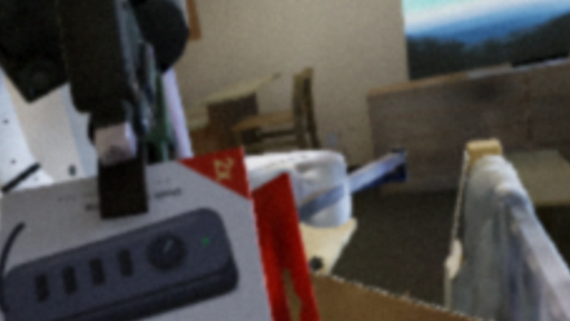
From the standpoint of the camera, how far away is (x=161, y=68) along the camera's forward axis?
0.31m

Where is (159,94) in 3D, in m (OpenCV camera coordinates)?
(-0.071, -0.037, 0.270)

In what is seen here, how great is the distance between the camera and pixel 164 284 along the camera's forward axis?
0.18 metres

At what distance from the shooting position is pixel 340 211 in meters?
0.76

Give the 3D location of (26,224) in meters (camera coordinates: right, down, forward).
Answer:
(-0.112, 0.027, 0.194)

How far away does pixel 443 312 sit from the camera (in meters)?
0.26

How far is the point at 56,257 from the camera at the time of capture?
18.5 cm

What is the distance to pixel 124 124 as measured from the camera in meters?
0.20

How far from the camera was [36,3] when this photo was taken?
29.3 centimetres

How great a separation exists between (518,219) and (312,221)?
0.995 ft

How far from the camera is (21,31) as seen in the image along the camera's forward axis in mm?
298

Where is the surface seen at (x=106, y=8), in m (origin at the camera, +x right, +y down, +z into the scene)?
(-0.076, -0.065, 0.204)

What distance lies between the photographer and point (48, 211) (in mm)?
197
